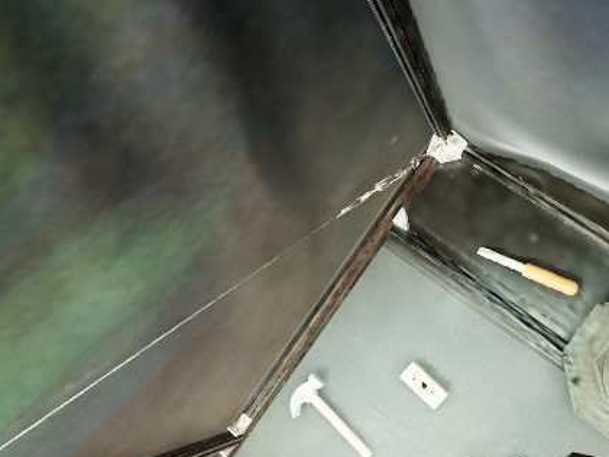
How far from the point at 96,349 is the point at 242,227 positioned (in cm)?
18.2

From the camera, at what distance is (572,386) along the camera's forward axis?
83.3 cm

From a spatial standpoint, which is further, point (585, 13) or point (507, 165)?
point (507, 165)

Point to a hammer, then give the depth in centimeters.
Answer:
(308, 389), 98.4 centimeters

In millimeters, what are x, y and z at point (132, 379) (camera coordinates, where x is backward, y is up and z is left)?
(-644, -157, 178)

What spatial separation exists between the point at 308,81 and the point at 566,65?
229 mm

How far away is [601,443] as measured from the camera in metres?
0.846

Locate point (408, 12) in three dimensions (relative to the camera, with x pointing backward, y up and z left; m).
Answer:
(-0.608, 0.217, -0.105)

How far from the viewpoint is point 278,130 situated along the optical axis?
22.89 inches

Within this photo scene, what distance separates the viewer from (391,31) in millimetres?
593

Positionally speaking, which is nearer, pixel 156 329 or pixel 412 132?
pixel 156 329

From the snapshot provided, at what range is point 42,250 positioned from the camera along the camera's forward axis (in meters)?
0.431

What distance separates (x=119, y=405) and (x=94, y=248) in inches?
9.99

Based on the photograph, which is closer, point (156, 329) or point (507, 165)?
point (156, 329)

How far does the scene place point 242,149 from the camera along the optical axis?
0.552 metres

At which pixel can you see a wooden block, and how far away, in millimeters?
(427, 395), 921 millimeters

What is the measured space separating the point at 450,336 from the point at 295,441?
0.310 metres

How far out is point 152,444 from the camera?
2.594ft

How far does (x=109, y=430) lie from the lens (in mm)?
670
